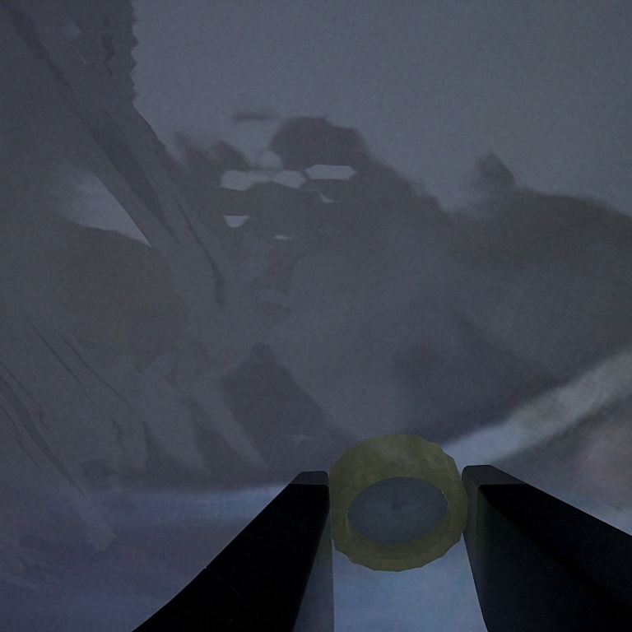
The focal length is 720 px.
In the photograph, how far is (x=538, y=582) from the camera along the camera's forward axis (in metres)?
0.077

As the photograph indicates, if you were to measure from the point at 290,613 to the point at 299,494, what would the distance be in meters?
0.031

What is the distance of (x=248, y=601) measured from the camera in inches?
2.55

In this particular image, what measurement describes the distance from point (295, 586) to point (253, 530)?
15mm

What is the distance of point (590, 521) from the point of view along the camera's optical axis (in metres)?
0.081

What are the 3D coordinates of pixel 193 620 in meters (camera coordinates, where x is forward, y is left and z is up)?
(0.062, 0.010, -0.026)

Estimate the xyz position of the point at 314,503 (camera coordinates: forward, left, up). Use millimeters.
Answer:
(90, 0, -23)

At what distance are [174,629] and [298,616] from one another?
0.035ft

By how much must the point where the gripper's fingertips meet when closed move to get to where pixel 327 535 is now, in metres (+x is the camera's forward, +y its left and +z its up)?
(-0.020, 0.009, 0.001)

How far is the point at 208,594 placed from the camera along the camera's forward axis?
6.6 cm

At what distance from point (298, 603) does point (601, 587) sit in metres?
0.027

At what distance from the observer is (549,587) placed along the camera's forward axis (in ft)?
0.244

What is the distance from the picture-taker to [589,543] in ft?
0.245

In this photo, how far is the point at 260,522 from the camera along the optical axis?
0.084 m

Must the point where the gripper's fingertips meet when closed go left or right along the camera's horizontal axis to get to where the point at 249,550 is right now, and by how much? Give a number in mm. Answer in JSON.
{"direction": "left", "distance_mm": 18}

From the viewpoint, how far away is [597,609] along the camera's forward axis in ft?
0.213

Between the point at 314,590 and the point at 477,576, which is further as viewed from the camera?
the point at 477,576

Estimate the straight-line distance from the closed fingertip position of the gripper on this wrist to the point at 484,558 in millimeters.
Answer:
18

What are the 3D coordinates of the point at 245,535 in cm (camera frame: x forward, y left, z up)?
(8.1, 0.8, -2.4)

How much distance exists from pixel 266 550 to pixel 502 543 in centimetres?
3.0

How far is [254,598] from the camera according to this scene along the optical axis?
6.5cm

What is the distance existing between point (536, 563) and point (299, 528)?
0.026 meters

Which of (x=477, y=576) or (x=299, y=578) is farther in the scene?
(x=477, y=576)

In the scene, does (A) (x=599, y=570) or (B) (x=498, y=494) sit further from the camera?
(B) (x=498, y=494)
